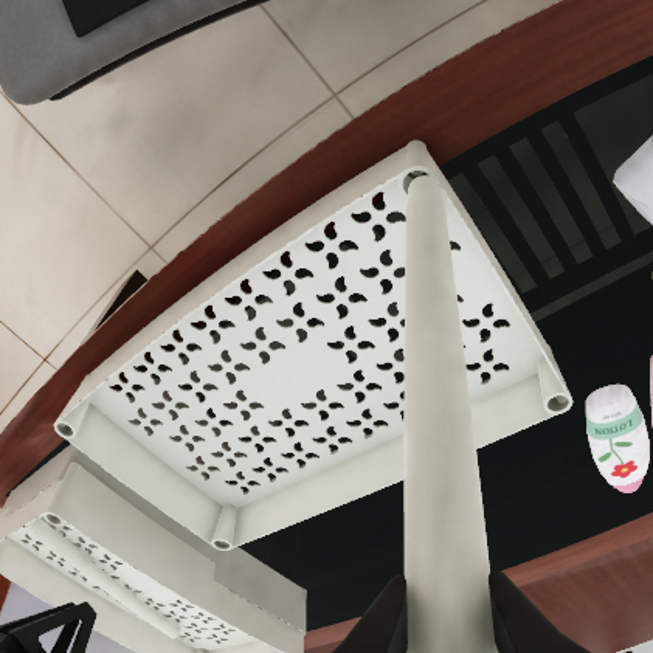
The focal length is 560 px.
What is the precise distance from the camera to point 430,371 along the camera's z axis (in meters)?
0.135

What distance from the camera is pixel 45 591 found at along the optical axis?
51.7 centimetres

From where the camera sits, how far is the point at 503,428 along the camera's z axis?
0.353 m

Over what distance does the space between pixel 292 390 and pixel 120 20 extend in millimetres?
414

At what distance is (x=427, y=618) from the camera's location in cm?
8.4

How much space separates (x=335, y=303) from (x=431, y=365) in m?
0.217

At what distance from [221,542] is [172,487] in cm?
6.5

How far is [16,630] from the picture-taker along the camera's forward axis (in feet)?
1.087

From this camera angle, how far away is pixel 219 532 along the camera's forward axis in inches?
18.06

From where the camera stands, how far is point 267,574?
56.8cm

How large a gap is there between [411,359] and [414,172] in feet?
0.555

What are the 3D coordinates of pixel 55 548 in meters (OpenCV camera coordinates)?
(-0.275, 0.202, 0.481)

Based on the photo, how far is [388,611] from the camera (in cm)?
8.1

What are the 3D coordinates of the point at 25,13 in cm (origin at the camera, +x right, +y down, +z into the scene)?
(-33.2, -33.7, 48.7)
